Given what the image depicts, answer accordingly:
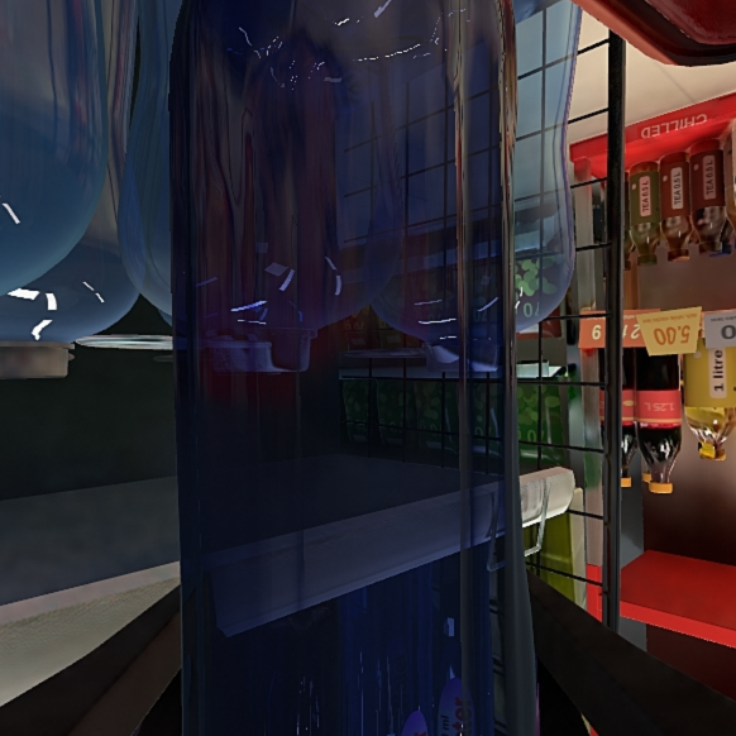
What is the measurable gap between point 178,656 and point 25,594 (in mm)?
174

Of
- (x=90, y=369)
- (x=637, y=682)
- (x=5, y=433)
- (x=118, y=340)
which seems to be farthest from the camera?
(x=90, y=369)

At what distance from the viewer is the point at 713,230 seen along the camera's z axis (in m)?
0.974

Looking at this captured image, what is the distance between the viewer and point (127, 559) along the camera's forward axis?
261 millimetres

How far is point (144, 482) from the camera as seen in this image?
0.455 metres

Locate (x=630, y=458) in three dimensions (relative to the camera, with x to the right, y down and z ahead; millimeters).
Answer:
(482, 166, 1037)

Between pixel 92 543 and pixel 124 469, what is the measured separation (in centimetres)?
17.6

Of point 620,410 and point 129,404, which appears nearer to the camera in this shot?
point 620,410

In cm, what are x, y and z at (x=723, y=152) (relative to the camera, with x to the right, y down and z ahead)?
(60.7, -36.8, 96.0)

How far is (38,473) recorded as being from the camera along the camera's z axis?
0.411 m

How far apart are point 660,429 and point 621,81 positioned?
72.3 cm

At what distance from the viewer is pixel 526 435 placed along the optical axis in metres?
1.440

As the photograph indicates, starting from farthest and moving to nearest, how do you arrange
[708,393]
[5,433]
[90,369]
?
[708,393]
[90,369]
[5,433]

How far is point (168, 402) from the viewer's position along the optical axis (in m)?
0.481

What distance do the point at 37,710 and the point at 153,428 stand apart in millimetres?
435

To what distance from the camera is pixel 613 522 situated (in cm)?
40.6

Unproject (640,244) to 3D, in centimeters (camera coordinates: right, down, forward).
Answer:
(52.3, -23.7, 107.9)

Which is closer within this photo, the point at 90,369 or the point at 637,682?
the point at 637,682

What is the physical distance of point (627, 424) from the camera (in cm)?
102.4

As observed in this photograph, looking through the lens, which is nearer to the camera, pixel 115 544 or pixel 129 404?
pixel 115 544

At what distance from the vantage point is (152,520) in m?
0.333

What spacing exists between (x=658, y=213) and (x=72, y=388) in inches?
41.32

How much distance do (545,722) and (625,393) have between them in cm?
103.1
